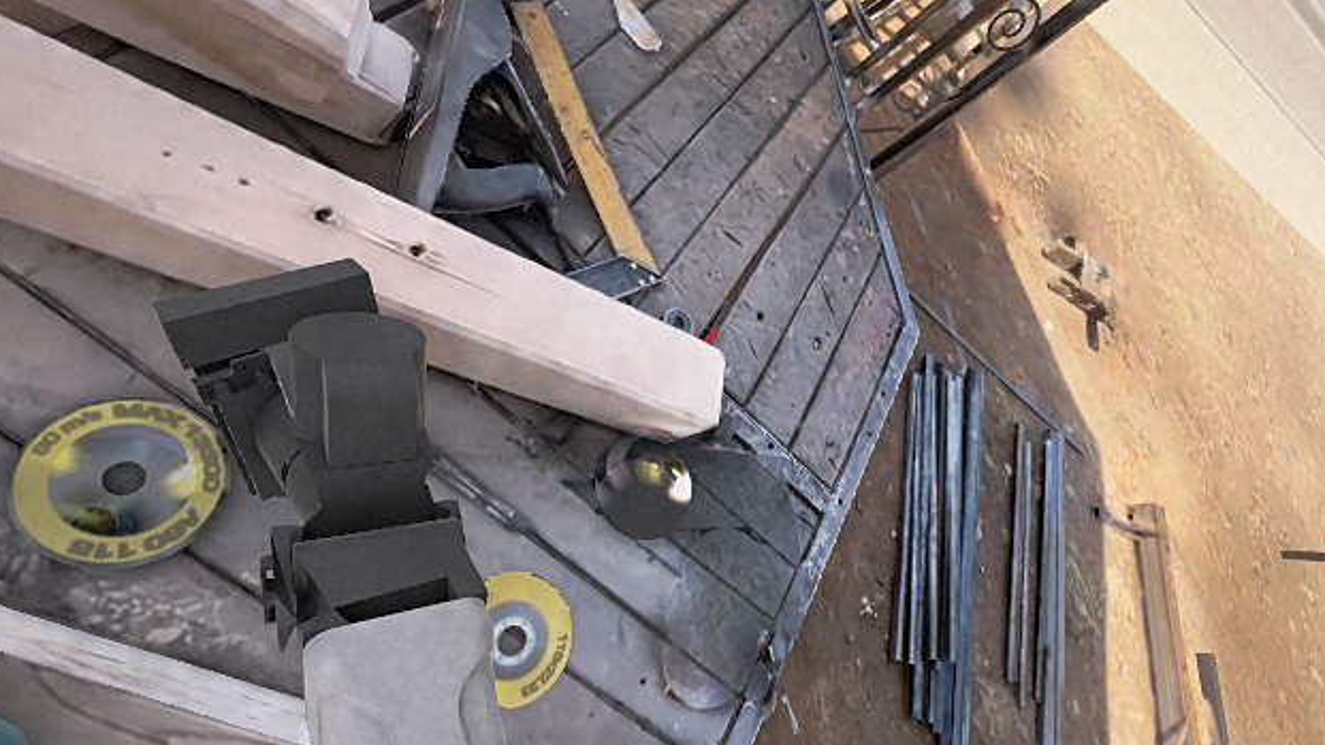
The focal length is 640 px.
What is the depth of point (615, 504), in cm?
59.2
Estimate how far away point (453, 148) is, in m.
0.546
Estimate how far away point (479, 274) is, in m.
0.466
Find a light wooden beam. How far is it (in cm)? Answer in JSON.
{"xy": [197, 195], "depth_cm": 37.3}
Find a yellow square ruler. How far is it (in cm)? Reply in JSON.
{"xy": [577, 127], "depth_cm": 66.0}
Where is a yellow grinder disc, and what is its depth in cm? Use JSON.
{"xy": [154, 526], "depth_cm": 41.4}
